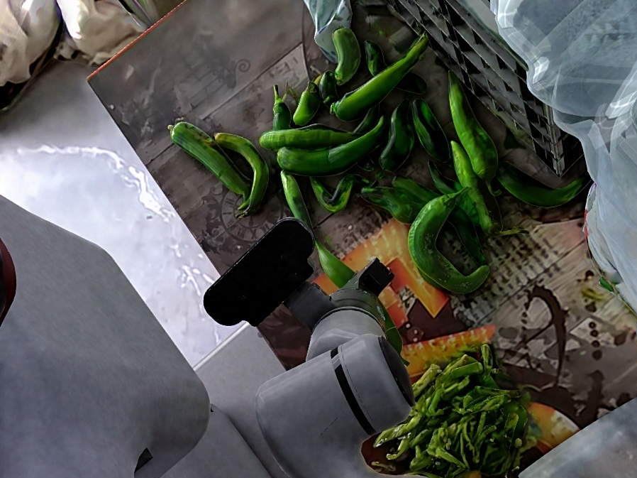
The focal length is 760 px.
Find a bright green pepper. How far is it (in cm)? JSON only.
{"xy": [470, 140], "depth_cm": 79.9}
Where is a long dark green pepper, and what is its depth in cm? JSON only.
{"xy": [460, 220], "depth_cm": 79.2}
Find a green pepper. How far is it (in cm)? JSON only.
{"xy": [452, 186], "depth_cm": 80.4}
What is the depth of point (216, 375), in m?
1.293
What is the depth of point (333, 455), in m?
0.431
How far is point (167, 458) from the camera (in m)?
0.552
